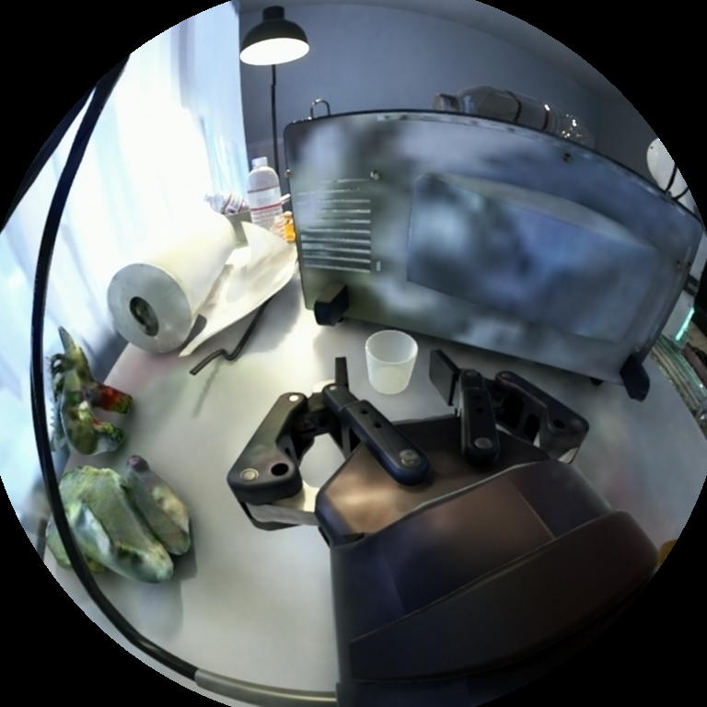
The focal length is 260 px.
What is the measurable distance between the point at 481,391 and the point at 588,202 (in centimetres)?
15.7

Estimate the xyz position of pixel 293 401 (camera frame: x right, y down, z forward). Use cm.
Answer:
(-2.6, 2.1, 11.0)

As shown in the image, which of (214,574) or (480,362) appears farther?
(480,362)

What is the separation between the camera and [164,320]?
0.234 meters

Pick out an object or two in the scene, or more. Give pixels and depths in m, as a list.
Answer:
- paper towel roll (162,297): 0.216 m
- green toy dinosaur (86,433): 0.127 m
- water bottle (259,179): 0.361 m
- power cord (263,305): 0.316 m
- toaster oven (385,185): 0.157 m
- floor lamp (273,78): 0.635 m

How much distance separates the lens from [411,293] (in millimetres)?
207

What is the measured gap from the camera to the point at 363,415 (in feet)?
0.299

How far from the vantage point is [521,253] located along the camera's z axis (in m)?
0.124

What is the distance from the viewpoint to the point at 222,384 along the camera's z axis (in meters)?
0.221

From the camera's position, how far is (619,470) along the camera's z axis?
0.394 feet

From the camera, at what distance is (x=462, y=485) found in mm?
64

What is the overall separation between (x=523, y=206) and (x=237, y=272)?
0.440 m

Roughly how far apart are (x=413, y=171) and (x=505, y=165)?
0.209 ft

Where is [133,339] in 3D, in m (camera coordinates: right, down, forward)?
(-0.270, -0.018, 0.235)

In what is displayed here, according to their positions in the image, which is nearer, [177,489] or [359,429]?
[359,429]

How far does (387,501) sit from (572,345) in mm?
216

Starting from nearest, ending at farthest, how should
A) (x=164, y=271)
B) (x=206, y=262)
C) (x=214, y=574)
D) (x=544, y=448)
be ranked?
(x=544, y=448) → (x=214, y=574) → (x=164, y=271) → (x=206, y=262)

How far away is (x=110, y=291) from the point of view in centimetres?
18.8
